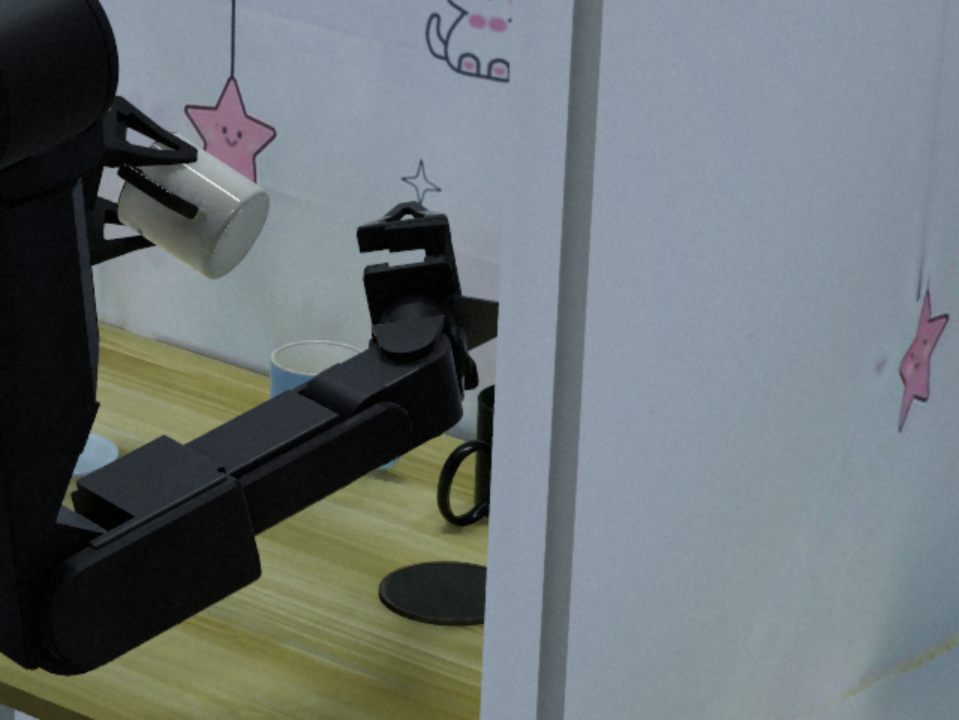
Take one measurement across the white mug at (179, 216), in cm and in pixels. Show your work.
Actual span ≈ 8.4 cm
Edges: (159, 247), (216, 159)
Span in the image = √((216 - 159)² + (247 - 159)²) = 105 px
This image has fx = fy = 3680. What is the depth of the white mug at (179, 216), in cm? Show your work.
Distance from the camera = focal length · actual span / span in the image = 3680 · 8.4 / 105 = 294.4 cm
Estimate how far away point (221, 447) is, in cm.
253.2
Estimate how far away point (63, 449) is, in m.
2.392
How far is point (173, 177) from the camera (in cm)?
293.2
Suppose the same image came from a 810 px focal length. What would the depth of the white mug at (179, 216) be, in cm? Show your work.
Distance from the camera = focal length · actual span / span in the image = 810 · 8.4 / 105 = 64.8 cm
